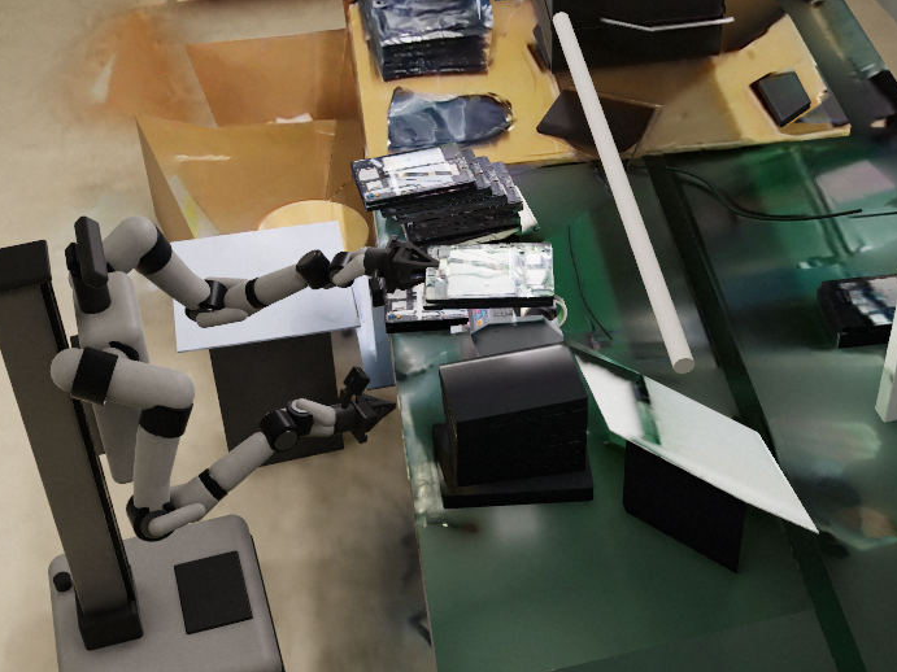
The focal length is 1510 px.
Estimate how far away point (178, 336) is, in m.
3.456
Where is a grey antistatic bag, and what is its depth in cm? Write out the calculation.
Position in the image: (445, 121)
Endpoints: (388, 121), (514, 121)
Span in pixels = 514 - 388 = 126 px
Physical span ≈ 31.7 cm
Distance from the camera = focal length * physical span / span in pixels = 1510 * 31.7 / 126 = 379.9 cm
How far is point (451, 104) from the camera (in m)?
3.820
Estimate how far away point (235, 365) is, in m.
3.721
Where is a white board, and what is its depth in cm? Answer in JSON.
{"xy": [756, 479], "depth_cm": 259.4}
